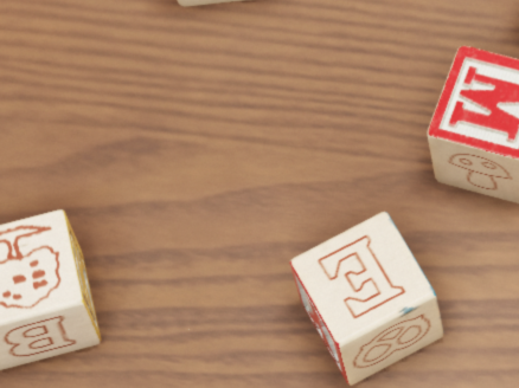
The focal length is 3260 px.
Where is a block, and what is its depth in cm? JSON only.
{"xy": [358, 304], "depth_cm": 87.5}
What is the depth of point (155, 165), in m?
0.931
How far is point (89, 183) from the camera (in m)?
0.929
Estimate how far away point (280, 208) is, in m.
0.923
